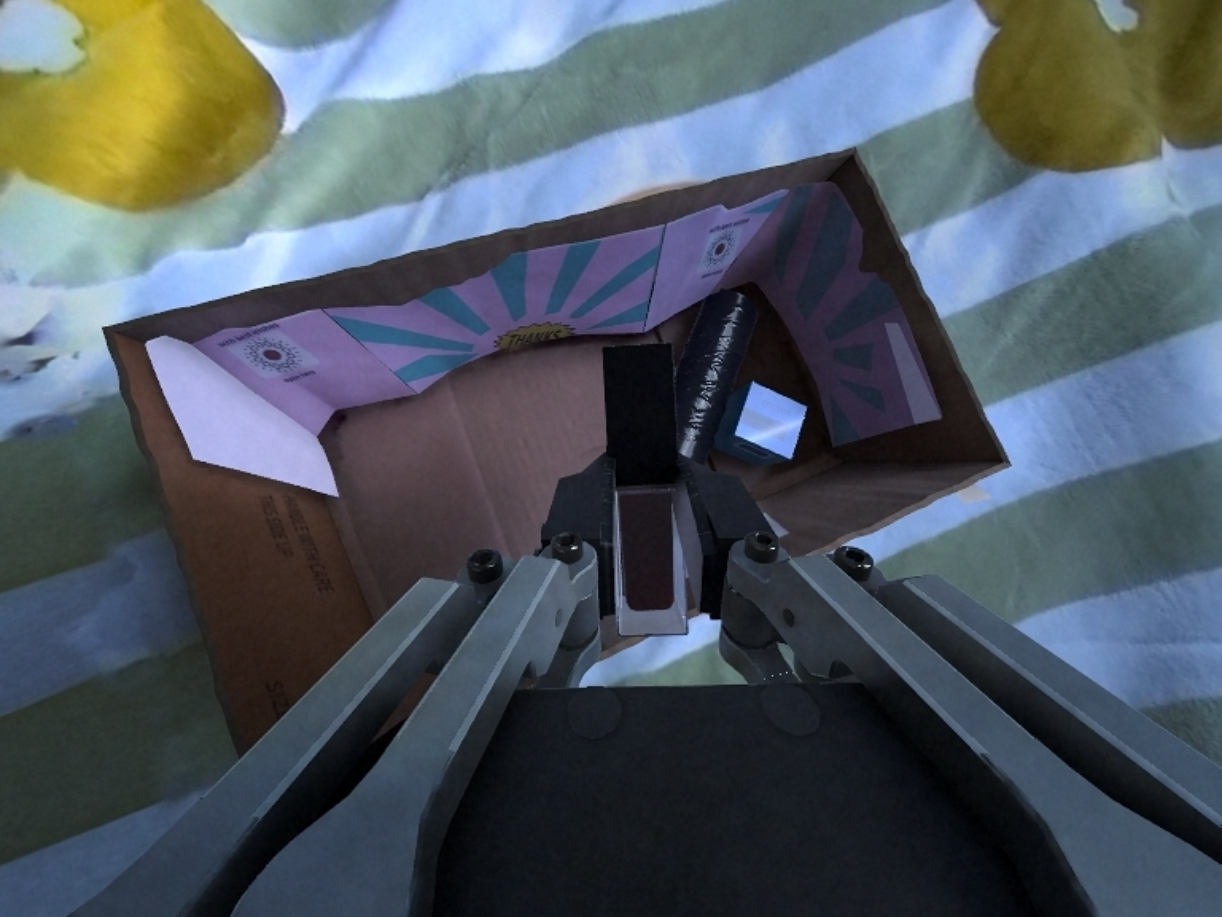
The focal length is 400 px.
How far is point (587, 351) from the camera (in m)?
0.26
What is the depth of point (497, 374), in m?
0.24
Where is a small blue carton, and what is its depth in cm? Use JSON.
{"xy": [767, 414], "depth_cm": 23.0}
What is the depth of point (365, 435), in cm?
22.8
